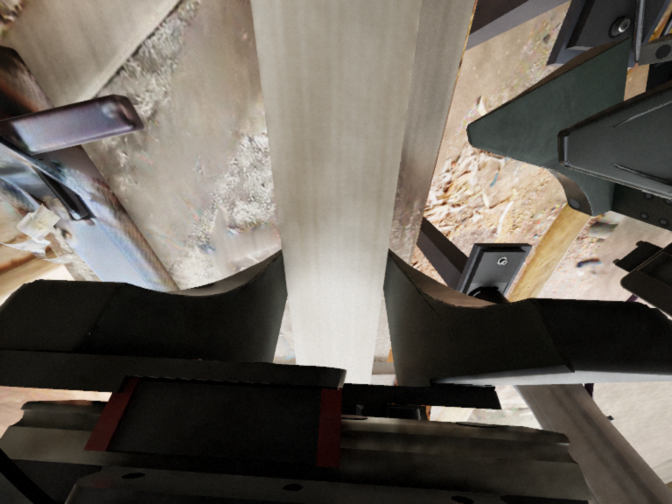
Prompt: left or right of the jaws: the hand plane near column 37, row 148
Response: Left.

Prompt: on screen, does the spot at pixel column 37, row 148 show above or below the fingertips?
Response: Above.

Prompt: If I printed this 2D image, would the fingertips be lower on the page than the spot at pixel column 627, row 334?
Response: No.

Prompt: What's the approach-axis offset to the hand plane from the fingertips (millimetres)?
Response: 103 millimetres.

